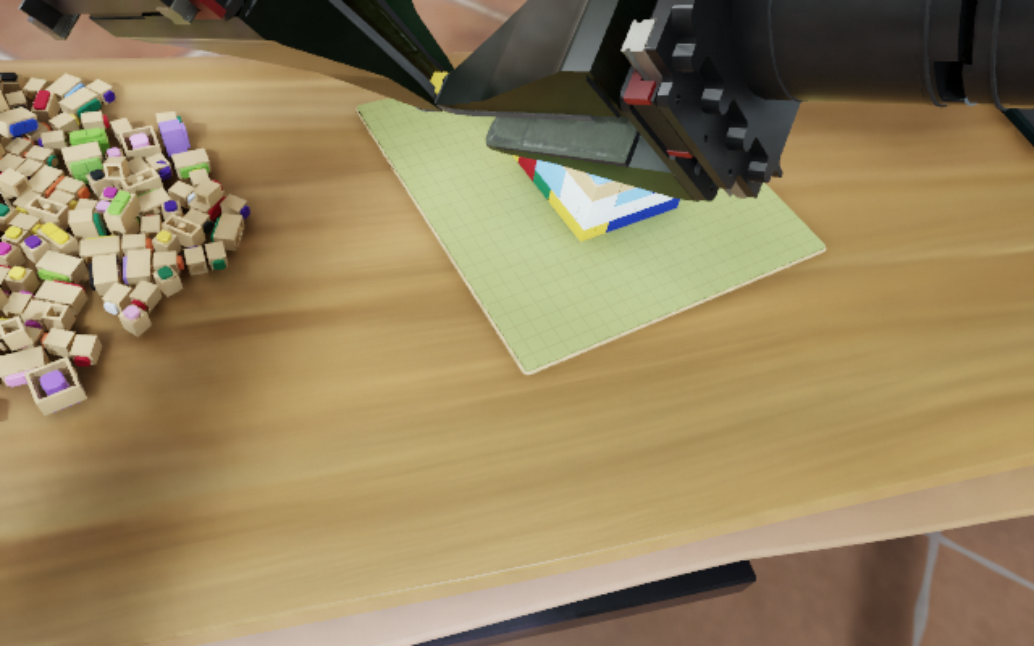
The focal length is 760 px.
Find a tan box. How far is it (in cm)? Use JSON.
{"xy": [49, 383], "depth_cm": 29.4}
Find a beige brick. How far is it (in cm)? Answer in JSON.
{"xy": [102, 276], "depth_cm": 33.0}
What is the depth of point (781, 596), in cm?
79.7
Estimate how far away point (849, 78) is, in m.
0.19
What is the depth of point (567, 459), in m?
0.32
